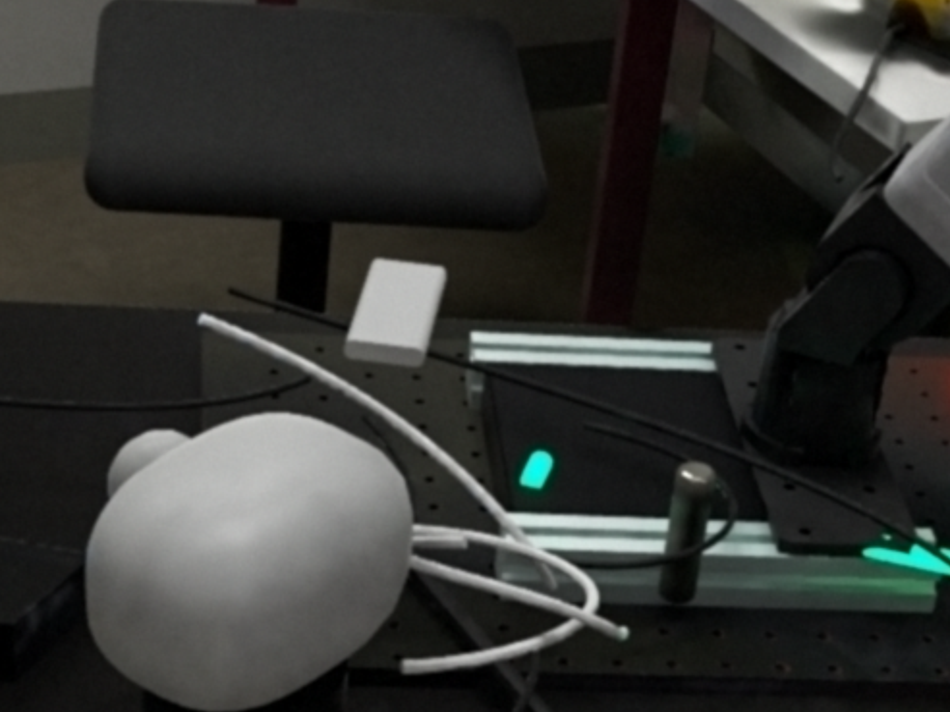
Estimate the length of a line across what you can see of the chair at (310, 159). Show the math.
True size ≈ 42.0 cm
Edges: (87, 146), (544, 174)
Size in pixels = √((544 − 87)² + (174 − 146)²) = 458 px
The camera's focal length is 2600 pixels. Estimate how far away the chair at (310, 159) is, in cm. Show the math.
Depth = focal length × true size ÷ size in pixels = 2600 × 42.0 ÷ 458 = 238.4 cm
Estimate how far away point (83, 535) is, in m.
1.259
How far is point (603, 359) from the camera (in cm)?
136.2
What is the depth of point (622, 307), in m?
2.824
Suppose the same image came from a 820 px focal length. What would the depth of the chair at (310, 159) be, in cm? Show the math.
Depth = focal length × true size ÷ size in pixels = 820 × 42.0 ÷ 458 = 75.2 cm
